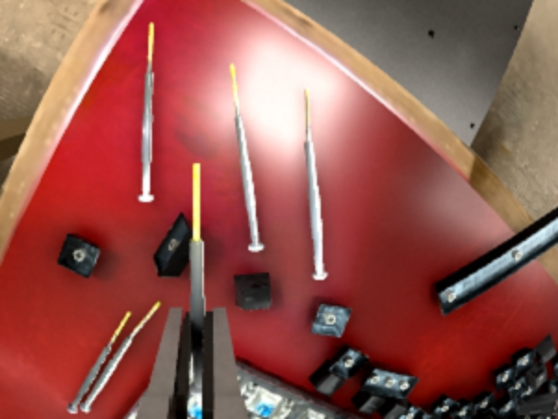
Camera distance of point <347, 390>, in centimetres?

23.0

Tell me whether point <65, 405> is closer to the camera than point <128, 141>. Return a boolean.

False

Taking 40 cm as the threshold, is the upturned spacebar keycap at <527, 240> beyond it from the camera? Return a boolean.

False

